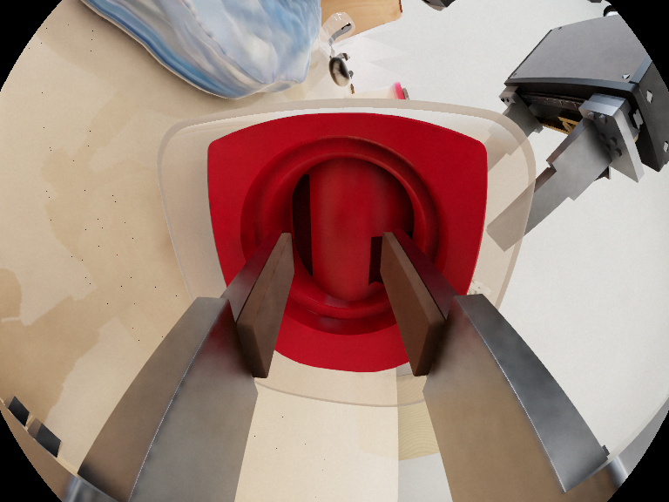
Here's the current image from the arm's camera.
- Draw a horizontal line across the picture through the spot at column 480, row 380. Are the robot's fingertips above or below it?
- Above
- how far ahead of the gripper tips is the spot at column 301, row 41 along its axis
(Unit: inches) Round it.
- 5 in
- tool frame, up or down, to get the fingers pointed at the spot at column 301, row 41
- Up
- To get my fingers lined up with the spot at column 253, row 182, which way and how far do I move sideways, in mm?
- Left 29 mm
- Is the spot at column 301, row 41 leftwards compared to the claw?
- Yes
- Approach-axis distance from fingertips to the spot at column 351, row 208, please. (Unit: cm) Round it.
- 2 cm
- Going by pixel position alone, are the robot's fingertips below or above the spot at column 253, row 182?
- Below
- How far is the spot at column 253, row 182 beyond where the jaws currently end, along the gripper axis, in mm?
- 11 mm
